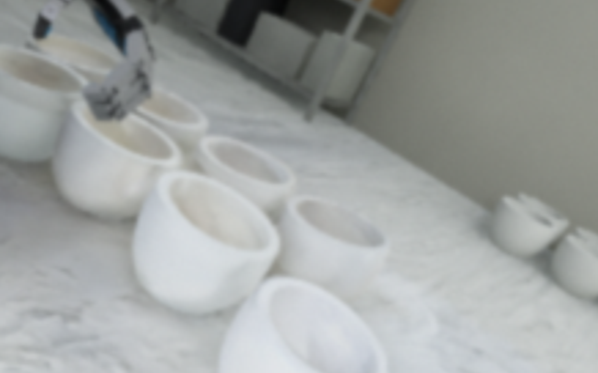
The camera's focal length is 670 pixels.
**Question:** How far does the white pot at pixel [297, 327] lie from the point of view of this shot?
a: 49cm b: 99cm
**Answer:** b

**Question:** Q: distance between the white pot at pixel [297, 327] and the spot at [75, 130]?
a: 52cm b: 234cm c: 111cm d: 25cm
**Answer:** a

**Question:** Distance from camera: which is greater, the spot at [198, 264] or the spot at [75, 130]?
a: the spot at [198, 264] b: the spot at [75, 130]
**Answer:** b

